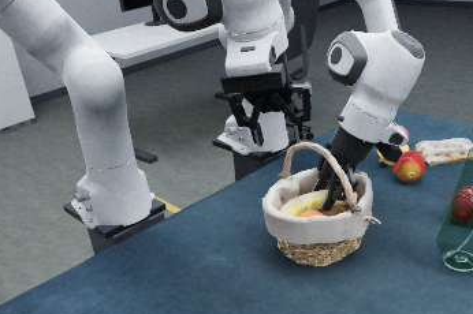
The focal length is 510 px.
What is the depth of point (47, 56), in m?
1.015
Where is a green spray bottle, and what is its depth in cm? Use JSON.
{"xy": [460, 251], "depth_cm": 91.2}
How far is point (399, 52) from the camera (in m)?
0.834
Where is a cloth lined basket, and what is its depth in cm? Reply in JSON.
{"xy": [338, 231], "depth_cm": 93.3}
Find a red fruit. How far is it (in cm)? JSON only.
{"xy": [406, 167], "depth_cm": 121.5}
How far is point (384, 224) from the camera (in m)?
1.104
